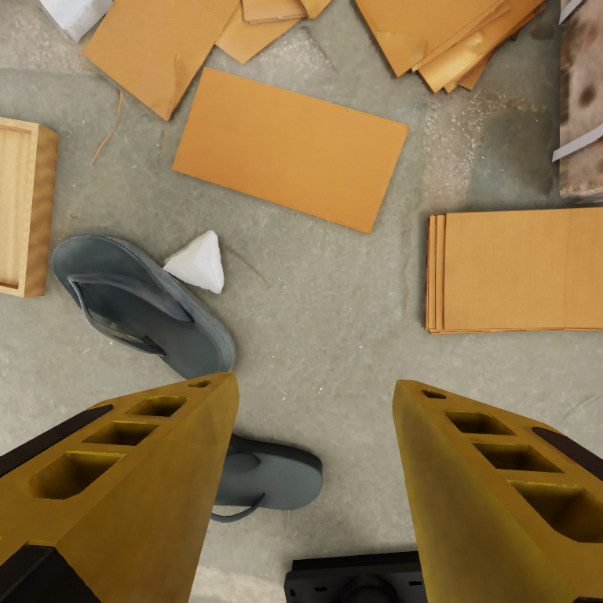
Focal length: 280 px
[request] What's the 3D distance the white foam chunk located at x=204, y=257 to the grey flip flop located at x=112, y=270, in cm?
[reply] 11.4 cm
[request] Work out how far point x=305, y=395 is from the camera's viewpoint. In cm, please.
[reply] 34.4 cm
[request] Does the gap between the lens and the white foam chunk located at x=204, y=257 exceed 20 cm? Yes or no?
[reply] yes
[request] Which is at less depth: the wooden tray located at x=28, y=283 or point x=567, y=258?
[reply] point x=567, y=258
